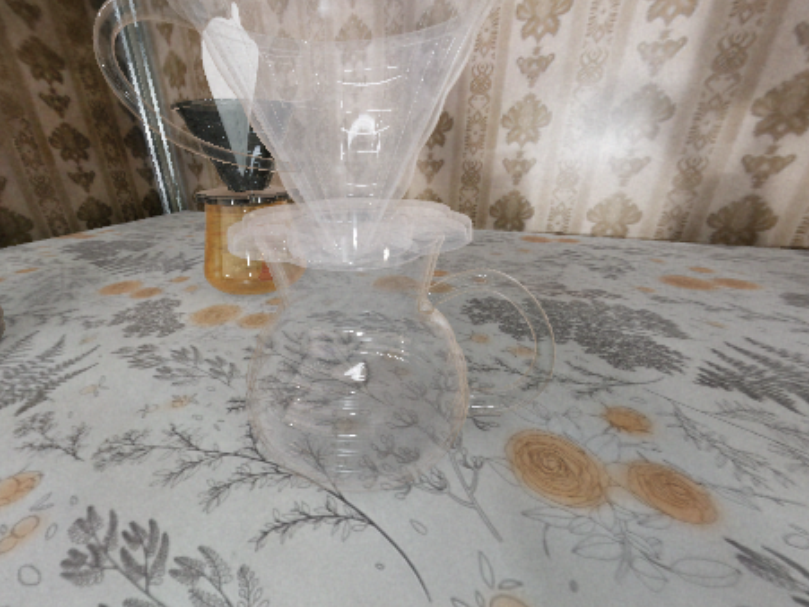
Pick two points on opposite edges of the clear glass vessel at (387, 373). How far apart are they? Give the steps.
True span ≈ 12.4 cm
Opposite edges: (245, 381), (554, 364)
Span in pixels = √((554 - 245)² + (381 - 364)²) = 309 px
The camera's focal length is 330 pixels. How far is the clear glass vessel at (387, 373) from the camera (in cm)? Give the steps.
Depth = focal length · true span / span in pixels = 330 · 12.4 / 309 = 13.2 cm
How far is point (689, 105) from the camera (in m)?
0.424
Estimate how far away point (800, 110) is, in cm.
38.8
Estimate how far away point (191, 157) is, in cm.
78.9
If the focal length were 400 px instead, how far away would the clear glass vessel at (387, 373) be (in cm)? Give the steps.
Depth = focal length · true span / span in pixels = 400 · 12.4 / 309 = 16.1 cm
